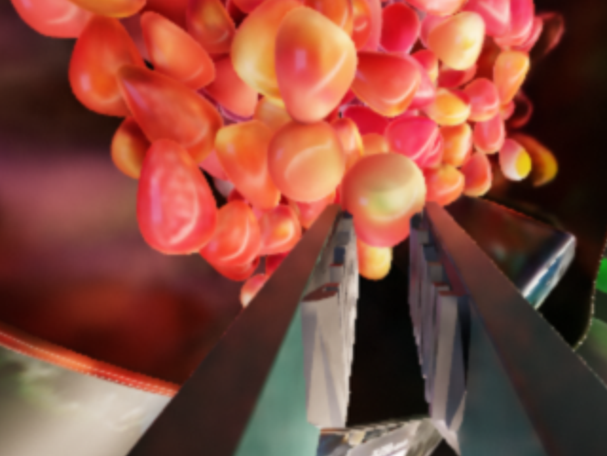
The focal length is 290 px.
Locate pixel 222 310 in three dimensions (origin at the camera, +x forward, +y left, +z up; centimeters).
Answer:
(12.9, 2.9, -3.5)

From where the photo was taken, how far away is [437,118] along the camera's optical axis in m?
0.142

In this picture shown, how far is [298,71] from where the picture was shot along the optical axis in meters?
0.075

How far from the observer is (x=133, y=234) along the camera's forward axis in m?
0.130

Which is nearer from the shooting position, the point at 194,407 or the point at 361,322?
the point at 194,407

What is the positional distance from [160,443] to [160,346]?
70 mm

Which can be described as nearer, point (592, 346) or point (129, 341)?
point (129, 341)

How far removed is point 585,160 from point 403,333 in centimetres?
15.1

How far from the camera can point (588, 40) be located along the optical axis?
133 millimetres

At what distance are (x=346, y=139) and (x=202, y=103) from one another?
5.4 cm

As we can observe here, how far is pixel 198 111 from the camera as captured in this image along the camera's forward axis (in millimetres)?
95

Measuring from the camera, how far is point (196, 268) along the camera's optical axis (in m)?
0.146

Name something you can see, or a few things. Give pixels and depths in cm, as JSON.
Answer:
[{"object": "red strawberry", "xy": [291, 151], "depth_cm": 8.9}, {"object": "small rounded fruit", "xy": [463, 143], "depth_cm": 14.2}, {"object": "orange-red fruit", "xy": [160, 103], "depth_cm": 9.1}]

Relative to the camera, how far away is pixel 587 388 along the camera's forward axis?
0.058 ft

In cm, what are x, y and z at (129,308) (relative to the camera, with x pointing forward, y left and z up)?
(9.1, 4.3, -2.2)

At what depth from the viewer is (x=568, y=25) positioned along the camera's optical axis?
0.141 meters

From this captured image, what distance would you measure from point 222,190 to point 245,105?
0.077 m

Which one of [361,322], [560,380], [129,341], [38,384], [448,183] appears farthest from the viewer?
[361,322]
